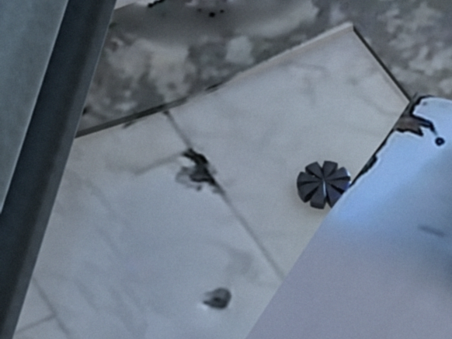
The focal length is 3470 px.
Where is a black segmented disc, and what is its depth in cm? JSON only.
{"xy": [316, 189], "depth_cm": 215.5}
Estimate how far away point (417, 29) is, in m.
2.232
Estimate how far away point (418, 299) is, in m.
1.842
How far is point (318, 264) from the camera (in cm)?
185.7
